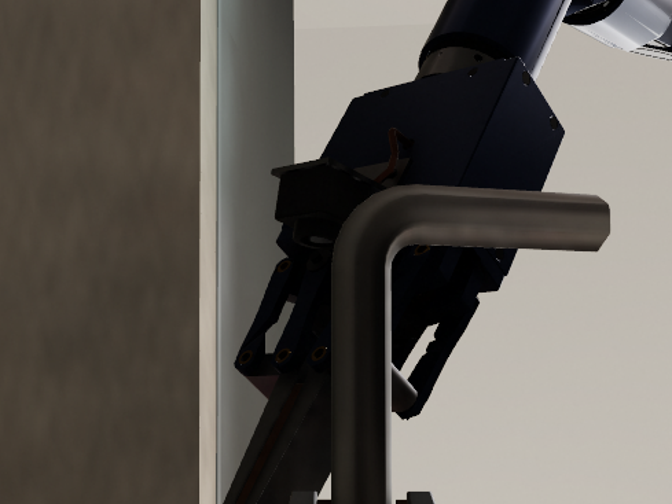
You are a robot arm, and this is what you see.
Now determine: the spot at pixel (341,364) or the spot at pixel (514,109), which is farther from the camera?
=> The spot at pixel (514,109).
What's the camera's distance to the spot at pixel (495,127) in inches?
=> 15.8 in.
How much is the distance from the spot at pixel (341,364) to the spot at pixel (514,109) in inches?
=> 9.3 in.
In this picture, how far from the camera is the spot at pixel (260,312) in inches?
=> 16.0 in.
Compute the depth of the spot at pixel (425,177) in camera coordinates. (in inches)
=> 15.6 in.
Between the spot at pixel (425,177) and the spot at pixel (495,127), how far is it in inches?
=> 1.2 in.
